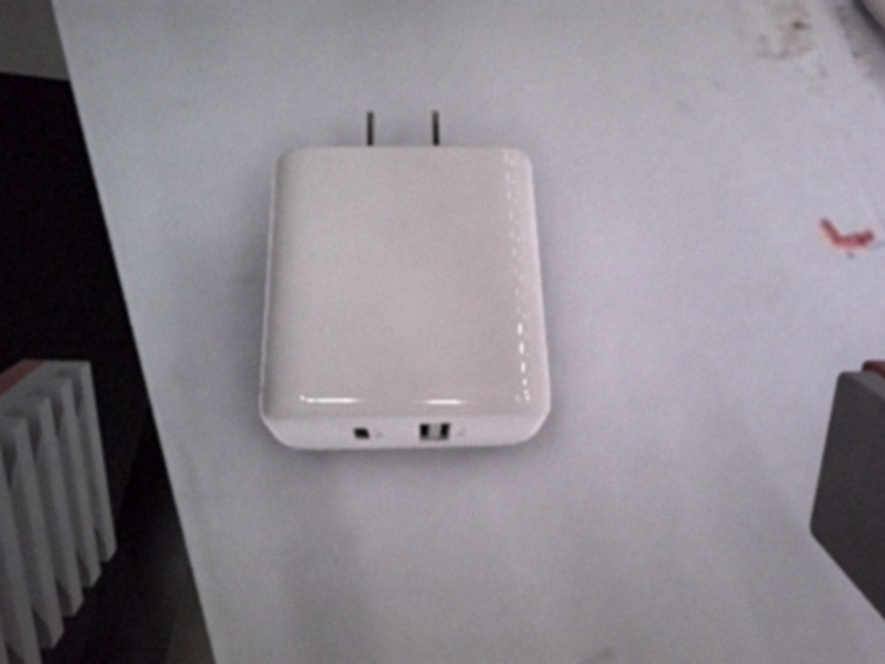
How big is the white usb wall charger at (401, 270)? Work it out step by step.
True span ~ 5.2 cm
Opposite edges: (399, 146), (405, 447)
Span in pixels = sqrt((405 - 399)**2 + (447 - 146)**2) = 301 px
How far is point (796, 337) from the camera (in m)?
0.154
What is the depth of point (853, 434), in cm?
7.1
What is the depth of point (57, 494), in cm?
6.4
